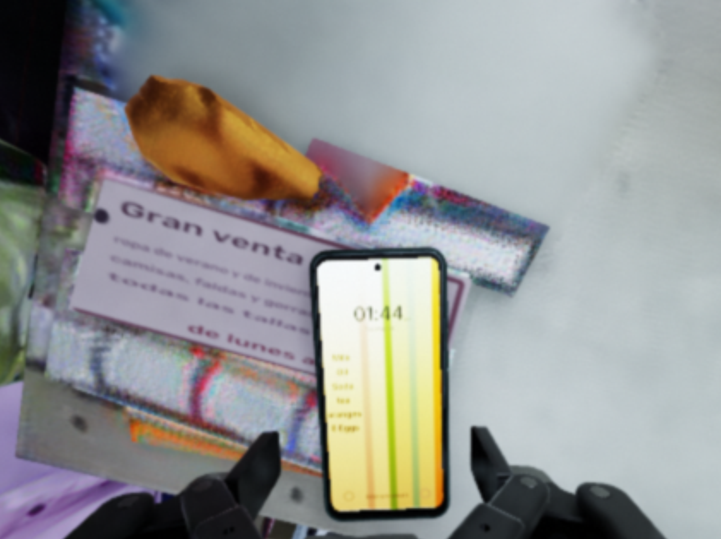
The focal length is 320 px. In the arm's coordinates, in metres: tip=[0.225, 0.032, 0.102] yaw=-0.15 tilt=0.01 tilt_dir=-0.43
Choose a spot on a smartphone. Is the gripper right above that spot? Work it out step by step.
Smartphone: at (405, 433)
Going straight down, the gripper lands at: (379, 405)
Gap right in the image ≈ 0.016 m
Gap up in the image ≈ -0.018 m
Image right, in the arm's axes = (cos(yaw), sin(yaw)) = (cos(-0.15), sin(-0.15)) = (0.989, -0.149)
Image up, in the arm's axes = (-sin(yaw), cos(yaw)) = (0.149, 0.989)
Move = gap right × image right + gap up × image up = 0.016 × (0.989, -0.149) + (-0.018) × (0.149, 0.989) = (0.013, -0.020) m
Goal = tip + move = (0.225, 0.032) + (0.013, -0.020) = (0.238, 0.012) m
Length of the move = √(0.013² + (-0.020)²) = 0.024 m
Lined up (within 0.02 m)? 0.024 ≥ 0.02, so no
